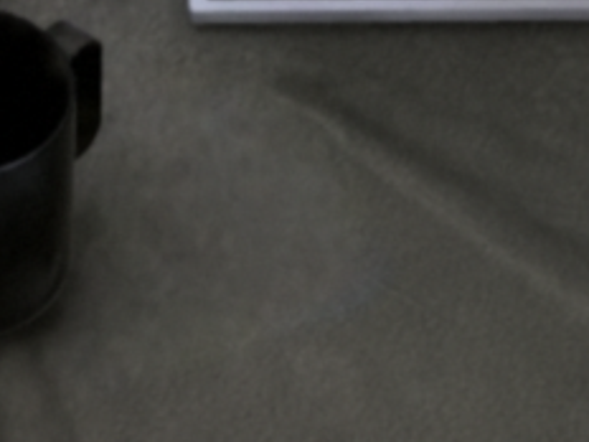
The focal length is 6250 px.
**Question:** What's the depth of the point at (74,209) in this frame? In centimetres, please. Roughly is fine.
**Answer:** 237

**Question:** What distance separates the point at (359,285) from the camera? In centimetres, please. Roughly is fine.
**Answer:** 235

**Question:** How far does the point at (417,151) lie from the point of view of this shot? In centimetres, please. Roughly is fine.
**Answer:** 239

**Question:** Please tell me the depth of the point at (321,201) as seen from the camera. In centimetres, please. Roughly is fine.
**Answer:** 237

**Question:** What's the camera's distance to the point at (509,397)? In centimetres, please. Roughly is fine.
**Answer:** 231

